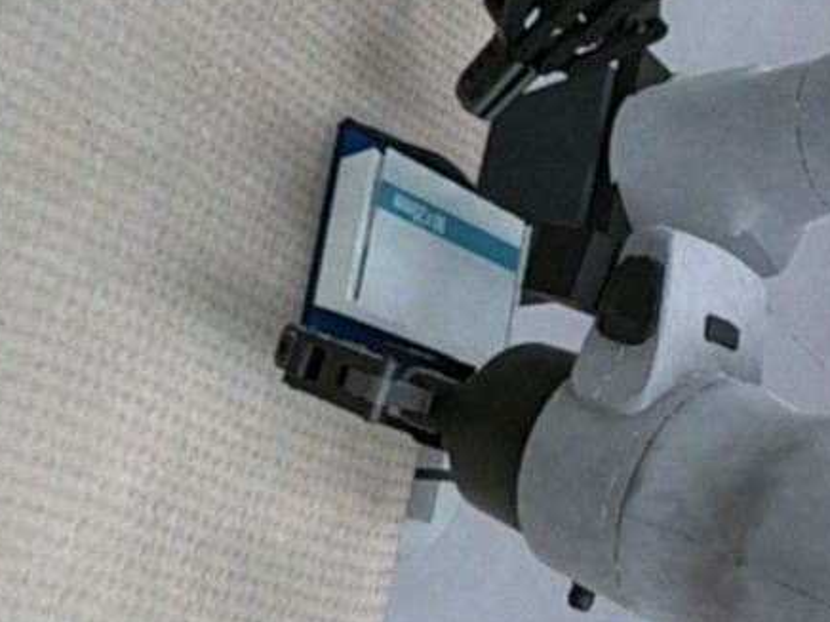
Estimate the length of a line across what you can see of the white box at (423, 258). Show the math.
Physical span ≈ 9.8 cm
Edge pixels: (395, 332), (453, 182)
Span in pixels = √((453 − 395)² + (332 − 182)²) = 161 px
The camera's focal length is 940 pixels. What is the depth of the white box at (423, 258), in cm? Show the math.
Depth = focal length × physical span ÷ span in pixels = 940 × 9.8 ÷ 161 = 57.2 cm
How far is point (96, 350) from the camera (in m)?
0.48
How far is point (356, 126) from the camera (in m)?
0.57
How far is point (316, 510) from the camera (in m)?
0.57
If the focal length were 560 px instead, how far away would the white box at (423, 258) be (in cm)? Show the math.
Depth = focal length × physical span ÷ span in pixels = 560 × 9.8 ÷ 161 = 34.1 cm
